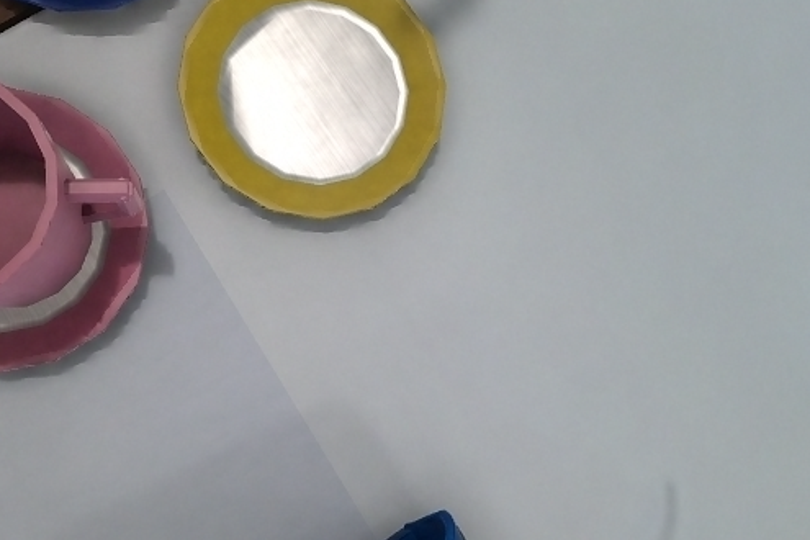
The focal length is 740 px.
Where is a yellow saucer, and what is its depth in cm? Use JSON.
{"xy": [265, 107], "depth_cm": 26.0}
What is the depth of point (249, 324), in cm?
25.7
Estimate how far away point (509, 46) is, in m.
0.28
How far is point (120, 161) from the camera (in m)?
0.24
